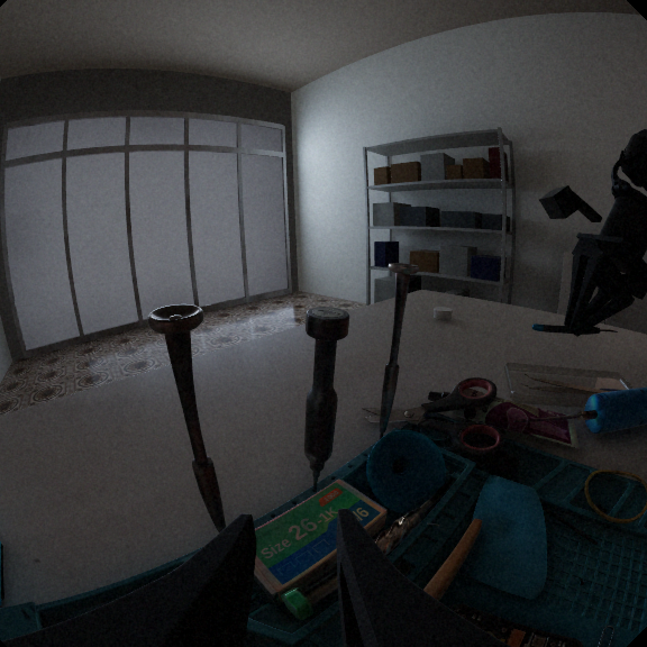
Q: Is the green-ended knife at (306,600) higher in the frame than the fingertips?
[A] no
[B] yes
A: A
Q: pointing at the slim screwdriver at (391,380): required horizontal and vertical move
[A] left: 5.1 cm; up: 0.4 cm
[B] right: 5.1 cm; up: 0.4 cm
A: B
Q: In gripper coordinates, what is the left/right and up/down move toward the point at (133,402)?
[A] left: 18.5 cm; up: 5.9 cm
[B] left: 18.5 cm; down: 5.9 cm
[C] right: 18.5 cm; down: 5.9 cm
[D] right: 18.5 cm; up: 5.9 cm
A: B
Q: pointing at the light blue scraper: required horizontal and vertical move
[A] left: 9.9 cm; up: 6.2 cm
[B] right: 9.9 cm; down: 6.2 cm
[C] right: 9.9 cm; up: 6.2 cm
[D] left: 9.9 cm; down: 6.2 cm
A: B
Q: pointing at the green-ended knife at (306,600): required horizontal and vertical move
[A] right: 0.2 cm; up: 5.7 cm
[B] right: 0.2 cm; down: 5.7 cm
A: B
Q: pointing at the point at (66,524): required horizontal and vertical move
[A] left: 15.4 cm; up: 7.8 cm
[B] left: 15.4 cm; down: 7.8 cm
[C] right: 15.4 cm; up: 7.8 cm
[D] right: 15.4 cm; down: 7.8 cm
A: B
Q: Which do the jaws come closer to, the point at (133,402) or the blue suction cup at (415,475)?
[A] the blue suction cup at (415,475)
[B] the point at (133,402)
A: A
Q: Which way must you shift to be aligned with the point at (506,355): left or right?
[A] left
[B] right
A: B
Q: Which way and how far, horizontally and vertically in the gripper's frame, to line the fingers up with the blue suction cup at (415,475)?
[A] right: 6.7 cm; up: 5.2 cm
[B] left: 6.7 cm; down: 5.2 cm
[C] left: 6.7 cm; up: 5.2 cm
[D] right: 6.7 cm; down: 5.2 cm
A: D
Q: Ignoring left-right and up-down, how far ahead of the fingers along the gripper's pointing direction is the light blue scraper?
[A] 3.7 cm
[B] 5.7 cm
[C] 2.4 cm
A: C
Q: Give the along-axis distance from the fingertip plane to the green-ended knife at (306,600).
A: 0.7 cm
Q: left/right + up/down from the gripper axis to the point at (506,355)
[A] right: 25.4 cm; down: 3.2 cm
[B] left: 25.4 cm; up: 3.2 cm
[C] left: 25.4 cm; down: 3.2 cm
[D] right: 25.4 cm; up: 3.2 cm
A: A
